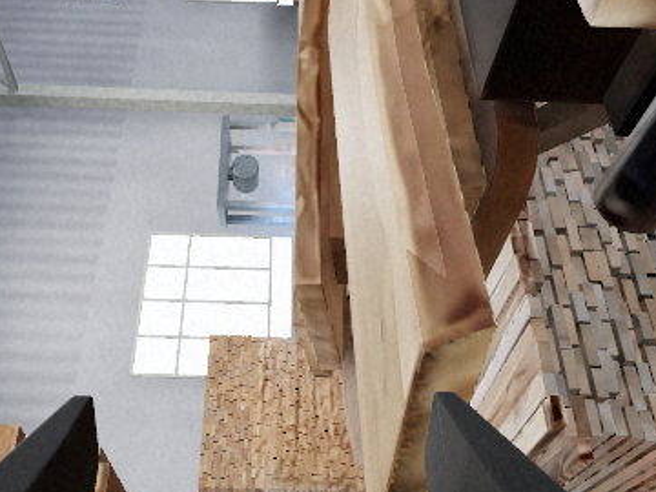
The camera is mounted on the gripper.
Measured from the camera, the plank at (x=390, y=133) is 33.1cm away.
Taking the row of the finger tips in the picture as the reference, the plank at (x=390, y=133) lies above it.
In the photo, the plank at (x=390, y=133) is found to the right of the gripper.
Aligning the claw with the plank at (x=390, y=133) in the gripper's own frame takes 5.6cm right and 4.5cm down.
